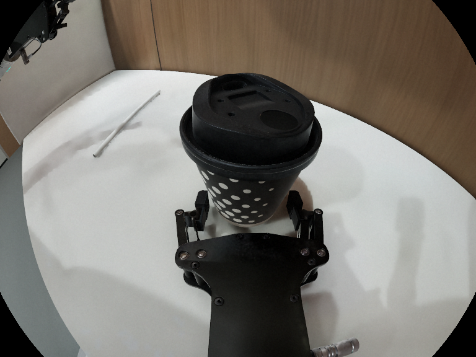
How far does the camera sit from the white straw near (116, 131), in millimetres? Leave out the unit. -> 251
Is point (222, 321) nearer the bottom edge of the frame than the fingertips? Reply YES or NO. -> YES
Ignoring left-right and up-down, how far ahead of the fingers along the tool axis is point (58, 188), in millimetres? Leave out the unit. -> 21
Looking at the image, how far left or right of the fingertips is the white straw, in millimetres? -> left: 212
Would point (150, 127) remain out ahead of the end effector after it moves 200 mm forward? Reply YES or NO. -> NO
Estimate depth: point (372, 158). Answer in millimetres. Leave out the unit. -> 219
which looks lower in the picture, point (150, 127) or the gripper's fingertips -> the gripper's fingertips
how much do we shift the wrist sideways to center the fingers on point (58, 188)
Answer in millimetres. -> left: 282
